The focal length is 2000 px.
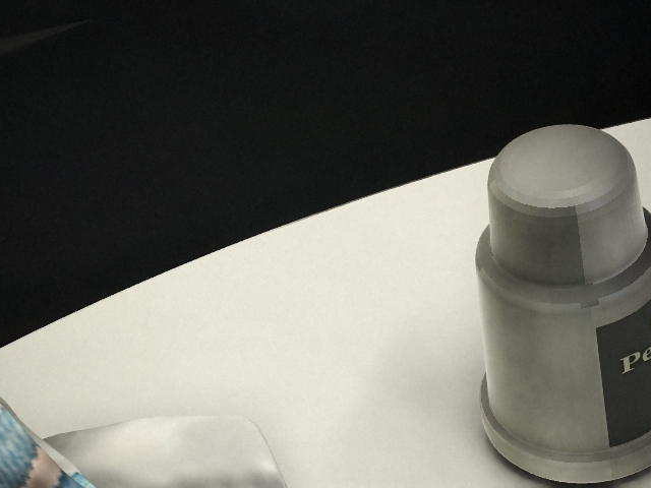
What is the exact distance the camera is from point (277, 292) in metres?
0.481

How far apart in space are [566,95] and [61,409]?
492mm

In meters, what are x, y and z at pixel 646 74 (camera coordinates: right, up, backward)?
(0.147, 0.078, -0.923)

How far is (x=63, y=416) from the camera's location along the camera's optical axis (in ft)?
1.509

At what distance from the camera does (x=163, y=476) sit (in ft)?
1.309

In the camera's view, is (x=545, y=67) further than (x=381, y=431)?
Yes

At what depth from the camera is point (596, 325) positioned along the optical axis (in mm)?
392

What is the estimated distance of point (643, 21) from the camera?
930 millimetres

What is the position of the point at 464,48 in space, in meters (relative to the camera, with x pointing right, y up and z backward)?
(0.065, 0.091, -0.936)

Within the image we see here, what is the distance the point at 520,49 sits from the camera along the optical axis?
3.048ft

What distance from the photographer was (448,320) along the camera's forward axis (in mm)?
463

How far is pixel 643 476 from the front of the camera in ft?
1.368

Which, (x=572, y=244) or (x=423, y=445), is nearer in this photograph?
(x=572, y=244)

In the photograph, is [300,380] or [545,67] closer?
[300,380]

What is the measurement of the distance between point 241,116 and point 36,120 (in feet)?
0.320

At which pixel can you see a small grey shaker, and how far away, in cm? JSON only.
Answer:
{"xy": [596, 400], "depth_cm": 40.3}

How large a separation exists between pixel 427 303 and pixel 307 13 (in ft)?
1.702

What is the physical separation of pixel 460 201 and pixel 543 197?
4.50 inches
